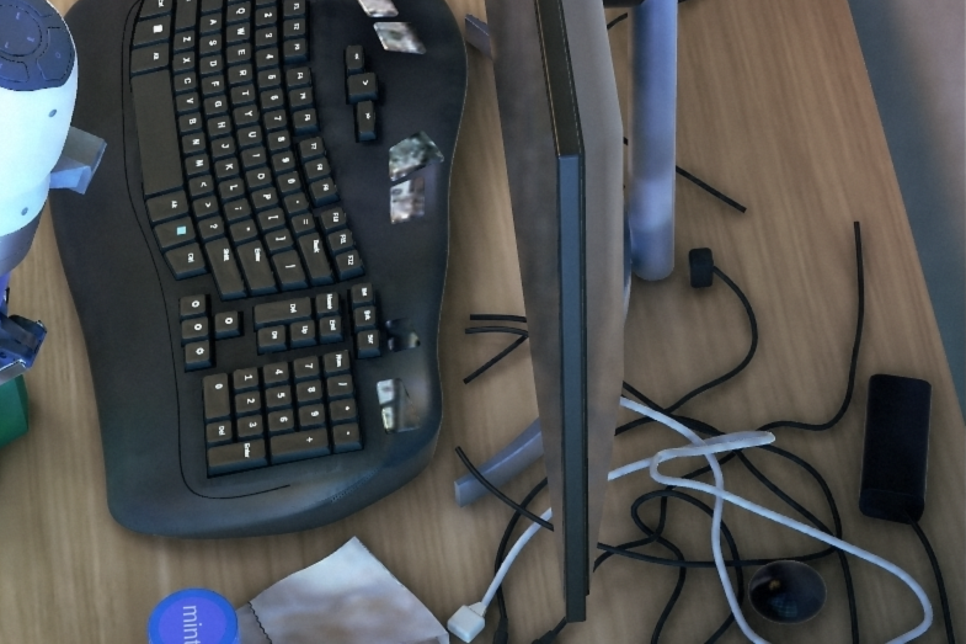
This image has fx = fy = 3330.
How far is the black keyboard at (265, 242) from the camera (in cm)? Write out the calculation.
Actual size ≈ 27.6 cm
Endpoints: (53, 227), (447, 256)
Apparent size = √((447 - 53)² + (256 - 227)²) = 395 px
Depth = focal length · actual size / apparent size = 3330 · 27.6 / 395 = 232.7 cm
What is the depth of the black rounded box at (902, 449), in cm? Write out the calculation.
Actual size ≈ 4.0 cm
Endpoints: (862, 446), (927, 451)
Apparent size = √((927 - 862)² + (451 - 446)²) = 65 px
Depth = focal length · actual size / apparent size = 3330 · 4.0 / 65 = 204.9 cm
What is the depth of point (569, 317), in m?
1.72
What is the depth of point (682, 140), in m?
2.29
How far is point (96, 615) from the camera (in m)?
2.08
